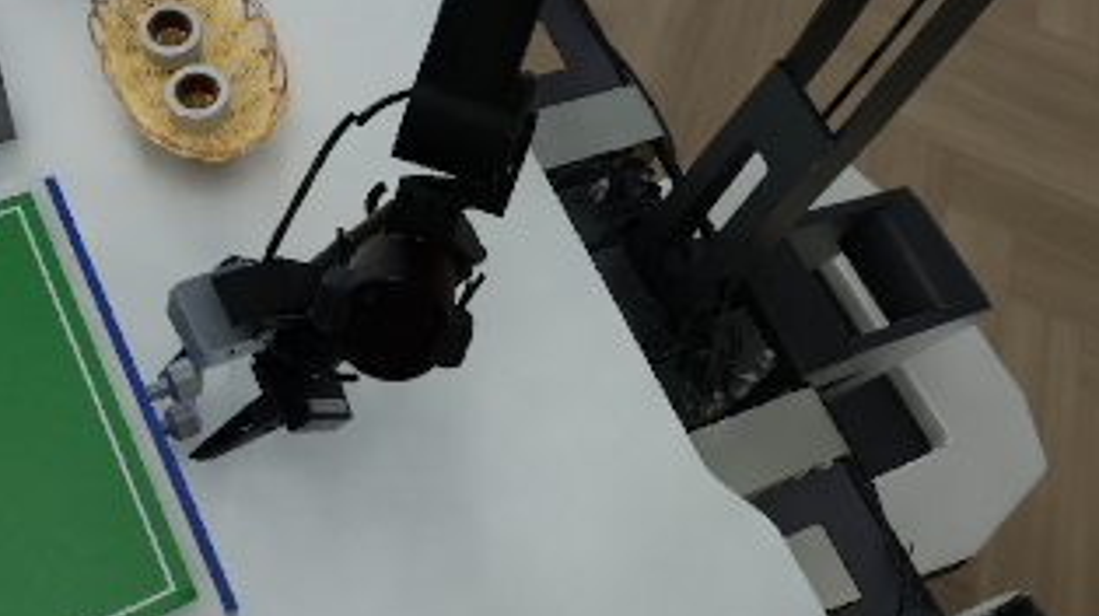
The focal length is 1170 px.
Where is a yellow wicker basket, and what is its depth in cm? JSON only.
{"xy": [134, 78], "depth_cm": 83.0}
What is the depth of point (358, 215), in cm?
82.5
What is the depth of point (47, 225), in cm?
62.5
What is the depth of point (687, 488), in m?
0.76
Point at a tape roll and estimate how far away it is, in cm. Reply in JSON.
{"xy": [197, 120], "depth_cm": 80.2}
